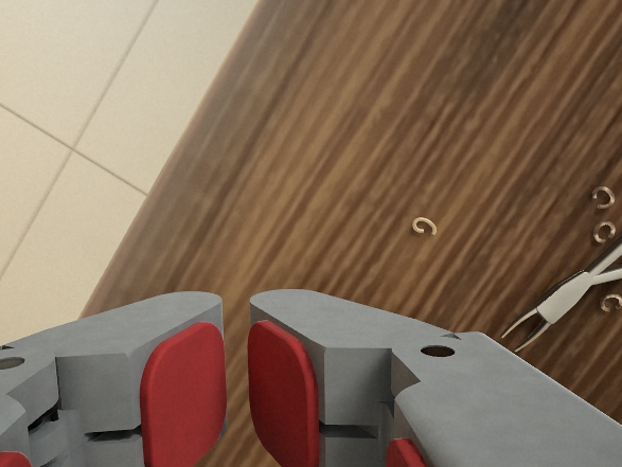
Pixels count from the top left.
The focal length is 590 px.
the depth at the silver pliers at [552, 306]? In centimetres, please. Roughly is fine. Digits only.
19

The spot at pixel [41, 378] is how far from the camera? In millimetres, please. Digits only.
99

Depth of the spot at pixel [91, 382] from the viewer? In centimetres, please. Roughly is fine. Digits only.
11

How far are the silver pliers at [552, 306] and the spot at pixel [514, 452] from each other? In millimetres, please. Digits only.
128

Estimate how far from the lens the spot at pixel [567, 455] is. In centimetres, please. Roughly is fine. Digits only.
7

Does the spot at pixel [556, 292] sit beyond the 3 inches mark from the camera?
yes

